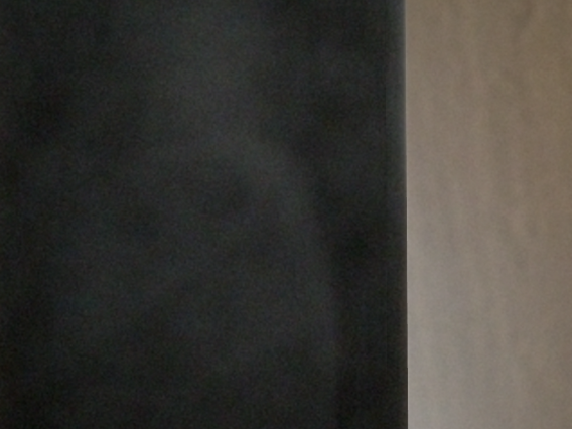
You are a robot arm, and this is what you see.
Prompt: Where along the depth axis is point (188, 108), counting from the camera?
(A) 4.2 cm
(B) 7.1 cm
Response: (B) 7.1 cm

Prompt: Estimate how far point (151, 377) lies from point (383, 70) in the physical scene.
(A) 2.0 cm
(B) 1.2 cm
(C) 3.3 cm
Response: (C) 3.3 cm

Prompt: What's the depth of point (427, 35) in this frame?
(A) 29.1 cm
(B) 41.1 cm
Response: (A) 29.1 cm

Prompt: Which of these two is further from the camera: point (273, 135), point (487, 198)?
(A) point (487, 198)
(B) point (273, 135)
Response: (A) point (487, 198)

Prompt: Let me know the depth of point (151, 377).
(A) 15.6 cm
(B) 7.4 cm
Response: (B) 7.4 cm

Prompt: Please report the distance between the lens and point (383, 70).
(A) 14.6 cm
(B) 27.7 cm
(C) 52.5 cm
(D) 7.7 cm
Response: (D) 7.7 cm

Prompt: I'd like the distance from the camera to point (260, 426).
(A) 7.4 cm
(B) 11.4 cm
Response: (A) 7.4 cm

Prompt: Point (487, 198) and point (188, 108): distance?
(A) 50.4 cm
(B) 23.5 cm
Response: (B) 23.5 cm

